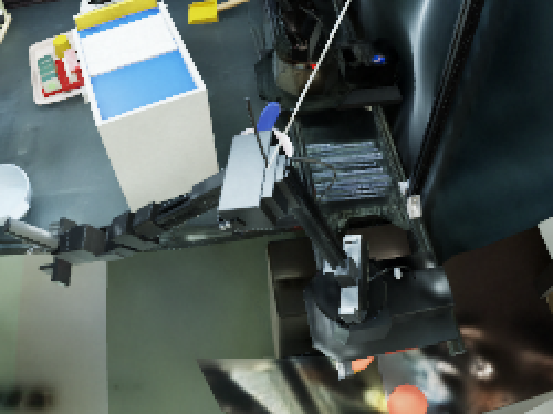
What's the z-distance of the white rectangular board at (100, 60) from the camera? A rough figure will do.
~80 cm
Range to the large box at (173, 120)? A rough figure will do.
~77 cm
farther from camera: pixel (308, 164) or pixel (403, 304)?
Pixel (308, 164)
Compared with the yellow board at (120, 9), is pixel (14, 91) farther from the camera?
Yep
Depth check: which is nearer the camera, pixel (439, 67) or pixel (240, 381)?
Pixel (439, 67)
